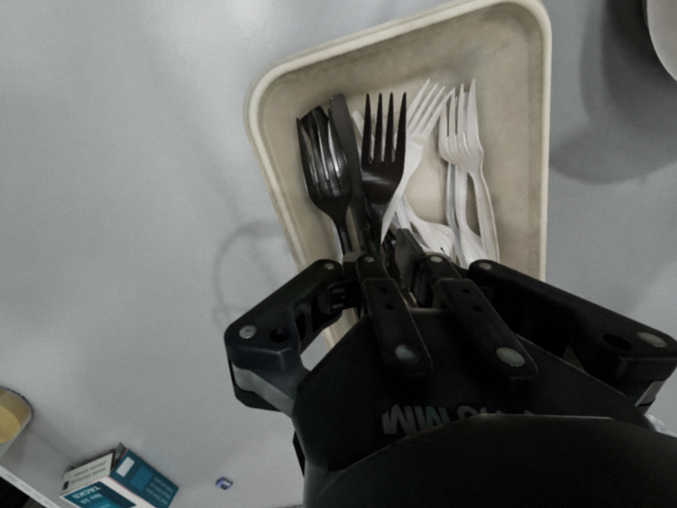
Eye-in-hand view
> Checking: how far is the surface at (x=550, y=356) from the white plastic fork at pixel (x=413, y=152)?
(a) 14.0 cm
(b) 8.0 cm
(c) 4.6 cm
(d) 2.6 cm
a
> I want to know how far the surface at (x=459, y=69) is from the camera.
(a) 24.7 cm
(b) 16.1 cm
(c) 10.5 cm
b
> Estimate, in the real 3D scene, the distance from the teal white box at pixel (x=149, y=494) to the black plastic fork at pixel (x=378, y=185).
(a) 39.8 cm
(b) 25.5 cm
a
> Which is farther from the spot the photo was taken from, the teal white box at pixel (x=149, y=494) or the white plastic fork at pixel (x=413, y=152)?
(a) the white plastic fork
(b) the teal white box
b
